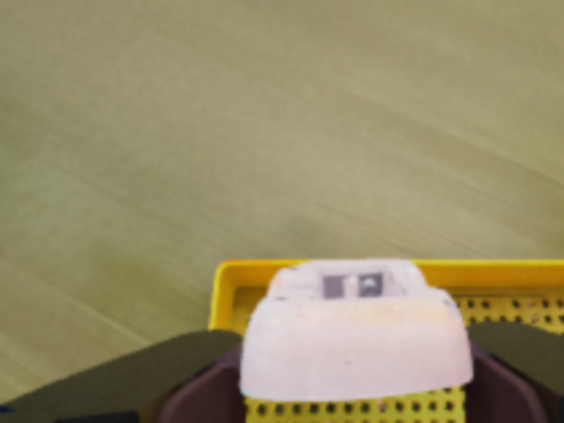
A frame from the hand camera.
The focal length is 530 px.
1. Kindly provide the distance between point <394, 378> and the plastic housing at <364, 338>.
1.0 cm
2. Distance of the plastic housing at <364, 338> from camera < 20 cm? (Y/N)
Y
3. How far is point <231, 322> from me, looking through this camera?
24.5 cm
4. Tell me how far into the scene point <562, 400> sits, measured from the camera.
9.8 cm
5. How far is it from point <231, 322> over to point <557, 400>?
16.3 cm
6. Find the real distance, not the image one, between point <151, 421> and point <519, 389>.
7.4 cm
